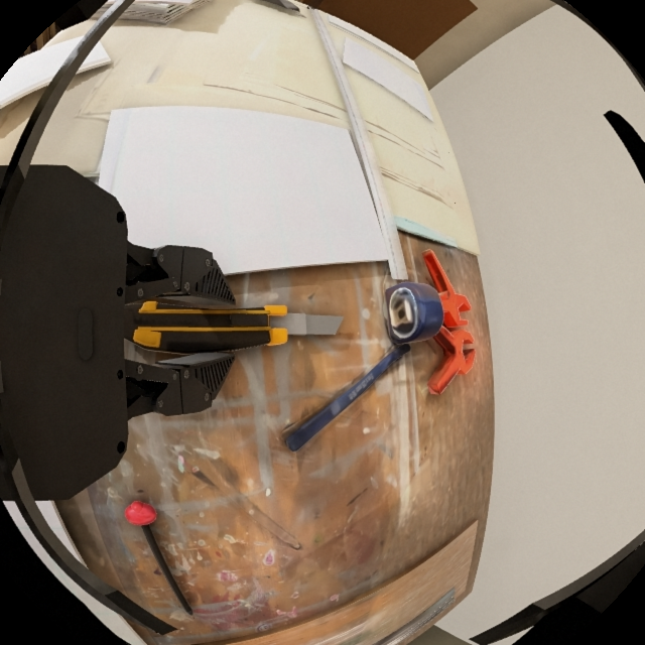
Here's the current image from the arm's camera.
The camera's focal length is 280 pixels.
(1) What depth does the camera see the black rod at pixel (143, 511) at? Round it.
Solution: 14 cm
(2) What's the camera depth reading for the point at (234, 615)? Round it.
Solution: 16 cm
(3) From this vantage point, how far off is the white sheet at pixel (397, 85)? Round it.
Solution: 46 cm
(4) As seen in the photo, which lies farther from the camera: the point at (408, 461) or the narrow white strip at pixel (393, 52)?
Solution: The narrow white strip at pixel (393, 52)
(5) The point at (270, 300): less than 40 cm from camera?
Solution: Yes
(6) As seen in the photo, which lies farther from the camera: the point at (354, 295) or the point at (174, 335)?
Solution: The point at (354, 295)
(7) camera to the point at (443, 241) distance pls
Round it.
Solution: 39 cm
